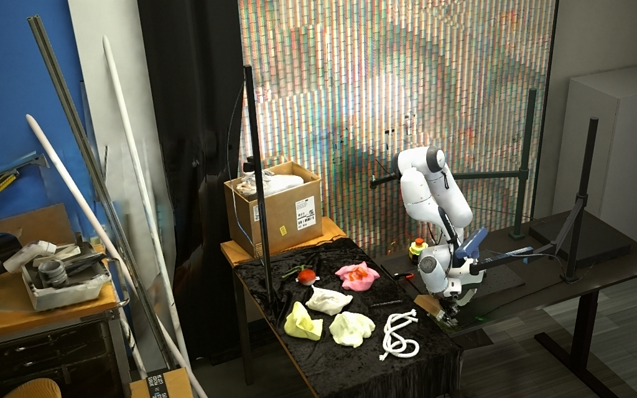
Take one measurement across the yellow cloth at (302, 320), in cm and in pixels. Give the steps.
Actual span ≈ 14.6 cm
Edges: (287, 317), (322, 325)
Apparent span = √((322 − 287)² + (325 − 317)²) = 36 px
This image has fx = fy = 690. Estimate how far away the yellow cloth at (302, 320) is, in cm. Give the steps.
Depth = focal length × actual span / apparent span = 690 × 14.6 / 36 = 279.8 cm
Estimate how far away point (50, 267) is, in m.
2.86
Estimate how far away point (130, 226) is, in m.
3.46
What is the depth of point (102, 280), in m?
2.80
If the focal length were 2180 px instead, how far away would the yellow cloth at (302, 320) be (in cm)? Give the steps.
Depth = focal length × actual span / apparent span = 2180 × 14.6 / 36 = 884.1 cm
